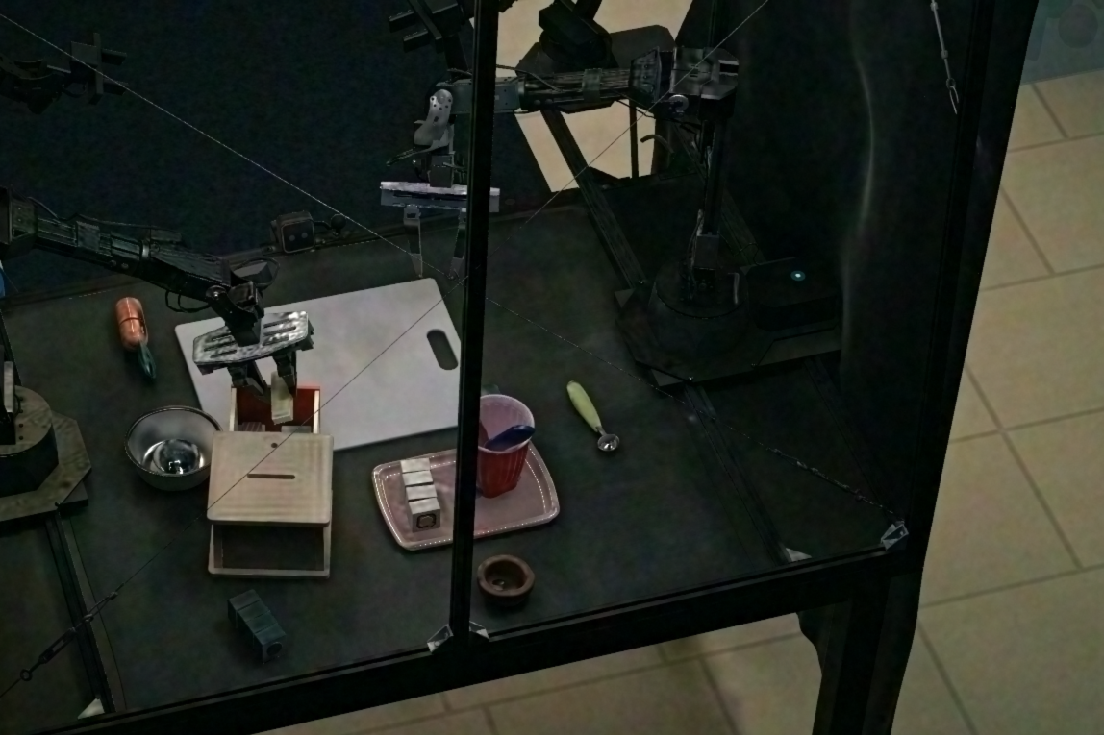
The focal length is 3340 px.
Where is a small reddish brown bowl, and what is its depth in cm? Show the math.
Pixel: (512, 576)
Edge pixels: (476, 581), (534, 581)
Apparent size = 534 − 476 = 58 px
Actual size ≈ 7.2 cm
Distance = focal length × actual size / apparent size = 3340 × 7.2 / 58 = 414.6 cm
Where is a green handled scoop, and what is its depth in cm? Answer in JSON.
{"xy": [589, 411], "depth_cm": 436.7}
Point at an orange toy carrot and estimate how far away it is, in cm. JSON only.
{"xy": [138, 330], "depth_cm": 441.5}
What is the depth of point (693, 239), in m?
4.389
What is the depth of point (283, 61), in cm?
599.7
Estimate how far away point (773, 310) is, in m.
4.433
